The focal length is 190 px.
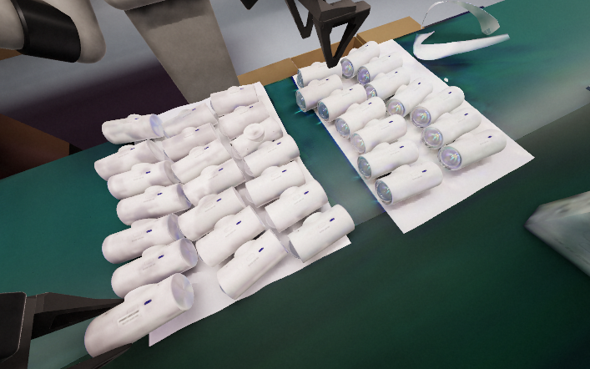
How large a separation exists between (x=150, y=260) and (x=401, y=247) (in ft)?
1.256

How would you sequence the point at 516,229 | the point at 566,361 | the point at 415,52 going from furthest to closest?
the point at 415,52
the point at 516,229
the point at 566,361

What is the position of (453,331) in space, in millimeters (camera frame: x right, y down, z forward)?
(221, 203, 267)

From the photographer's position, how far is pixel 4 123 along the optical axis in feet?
2.380

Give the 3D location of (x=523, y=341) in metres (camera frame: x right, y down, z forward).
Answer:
(0.309, 0.212, 0.257)

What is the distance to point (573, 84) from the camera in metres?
0.432

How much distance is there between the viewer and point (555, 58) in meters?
0.471

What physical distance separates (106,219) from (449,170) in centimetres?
65.0

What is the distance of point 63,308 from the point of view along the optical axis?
7.92 inches

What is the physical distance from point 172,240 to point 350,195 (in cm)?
30.6

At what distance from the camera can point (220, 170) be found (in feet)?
1.097

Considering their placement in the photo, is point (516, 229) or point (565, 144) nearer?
point (516, 229)

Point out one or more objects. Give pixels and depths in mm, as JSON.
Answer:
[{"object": "white cylinder", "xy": [102, 337], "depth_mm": 217}, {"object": "lamp", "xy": [485, 139], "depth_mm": 329}]

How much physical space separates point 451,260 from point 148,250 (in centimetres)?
47.0

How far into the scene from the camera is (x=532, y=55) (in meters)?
0.479

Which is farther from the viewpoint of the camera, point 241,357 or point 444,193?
point 444,193

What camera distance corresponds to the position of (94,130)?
4.787 feet

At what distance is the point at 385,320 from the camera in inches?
10.87
